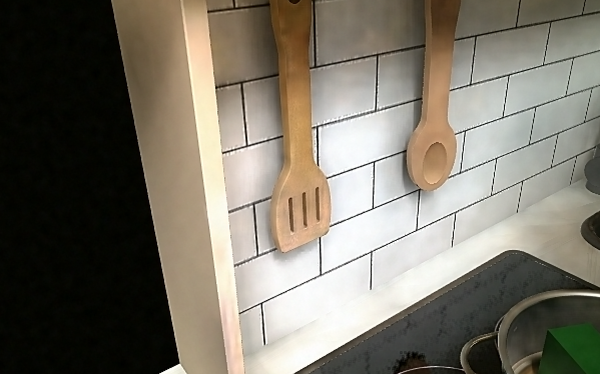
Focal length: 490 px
### In this picture, how far from the camera is the wooden spoon at 437,163? (in metres)
0.356 m

### What is the Euclidean distance between point 513,290 and the wooden spoon at 437,163? (in metres)
0.121 m

### Give me the depth of the wooden slotted spatula at 290,231. (in metres)
0.294 m

### which one closer to camera, point 513,290 or point 75,270?
point 513,290

### the depth at point 348,114? (in metres)
0.318 m

### how far point 242,192 from the wooden slotted spatula at 290,231
(in metres)
0.037 m

